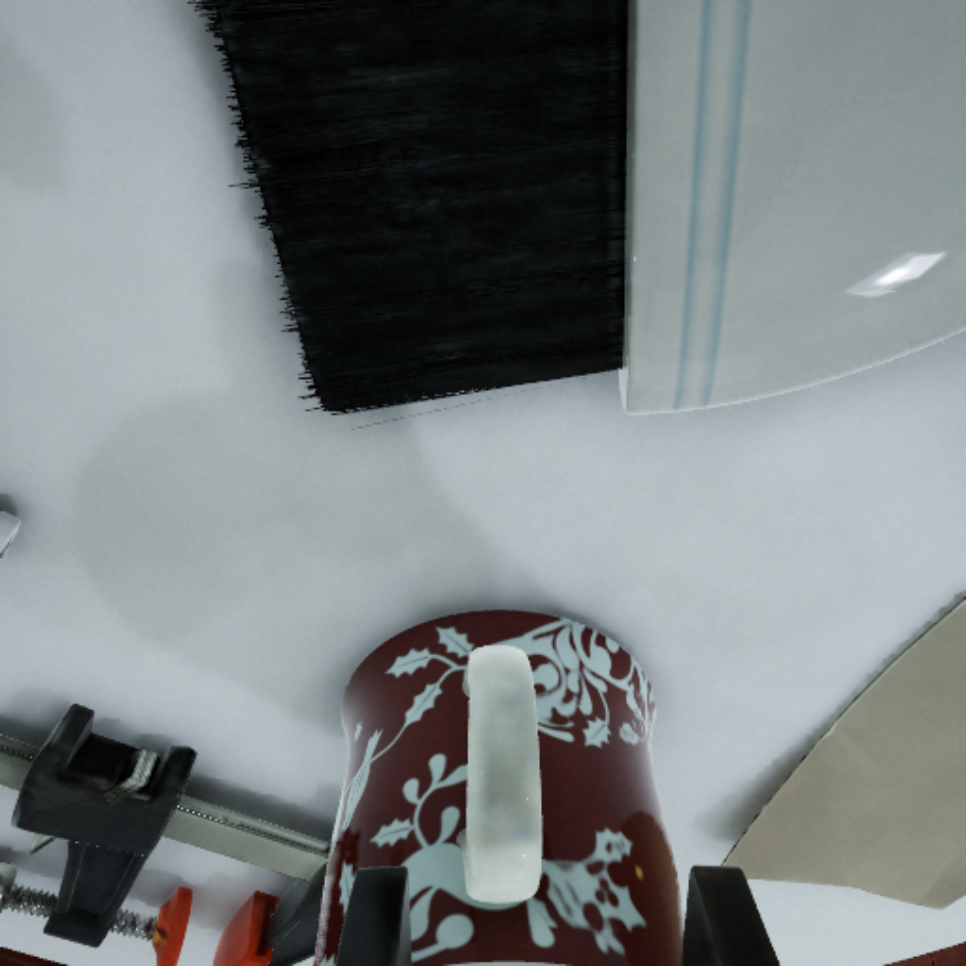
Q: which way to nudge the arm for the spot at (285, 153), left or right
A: Hmm, left.
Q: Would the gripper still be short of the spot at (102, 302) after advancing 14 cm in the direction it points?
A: nope
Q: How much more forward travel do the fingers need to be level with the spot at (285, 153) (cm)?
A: That'd be 4.8 cm.
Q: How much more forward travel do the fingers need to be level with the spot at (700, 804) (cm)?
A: The spot at (700, 804): 13.9 cm.
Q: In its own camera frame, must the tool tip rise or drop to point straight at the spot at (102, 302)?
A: Up, toward the spot at (102, 302).
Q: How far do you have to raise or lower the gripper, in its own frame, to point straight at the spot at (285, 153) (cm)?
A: Shift 10.6 cm up to line up.
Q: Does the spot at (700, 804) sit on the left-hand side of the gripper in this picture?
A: nope
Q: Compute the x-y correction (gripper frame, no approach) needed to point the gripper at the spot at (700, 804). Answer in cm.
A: The gripper should go 6.3 cm right and 9.1 cm down.
